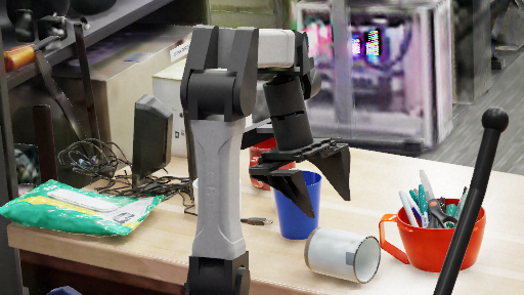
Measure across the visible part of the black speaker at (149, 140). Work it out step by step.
Real span ≈ 6.9 cm
Endpoints: (133, 140), (171, 142)
Span in pixels = √((171 - 133)² + (142 - 140)²) = 38 px
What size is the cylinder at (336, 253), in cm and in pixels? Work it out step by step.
Real span ≈ 11.7 cm
Endpoints: (305, 247), (379, 262)
Span in pixels = √((379 - 305)² + (262 - 247)²) = 76 px
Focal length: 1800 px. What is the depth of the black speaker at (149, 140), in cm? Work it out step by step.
Distance from the camera = focal length · real span / span in pixels = 1800 · 6.9 / 38 = 326.8 cm
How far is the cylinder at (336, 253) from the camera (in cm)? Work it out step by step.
Distance from the camera = focal length · real span / span in pixels = 1800 · 11.7 / 76 = 277.1 cm
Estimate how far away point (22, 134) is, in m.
3.951
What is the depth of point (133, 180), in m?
3.144
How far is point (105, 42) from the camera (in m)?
4.103
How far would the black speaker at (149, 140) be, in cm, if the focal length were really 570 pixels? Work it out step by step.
Distance from the camera = focal length · real span / span in pixels = 570 · 6.9 / 38 = 103.5 cm
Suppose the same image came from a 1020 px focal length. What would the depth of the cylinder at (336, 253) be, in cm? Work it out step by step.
Distance from the camera = focal length · real span / span in pixels = 1020 · 11.7 / 76 = 157.0 cm
